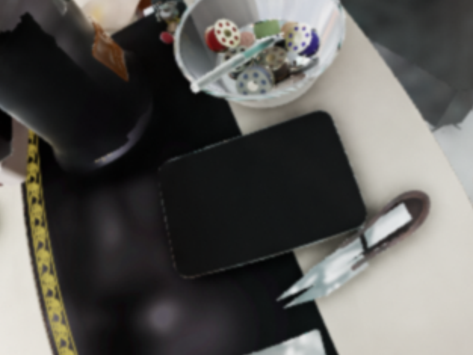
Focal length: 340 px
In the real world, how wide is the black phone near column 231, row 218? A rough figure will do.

7 centimeters

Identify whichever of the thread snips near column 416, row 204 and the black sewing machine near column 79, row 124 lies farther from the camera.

the black sewing machine

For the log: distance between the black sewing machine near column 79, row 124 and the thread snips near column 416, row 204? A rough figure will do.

20 centimeters

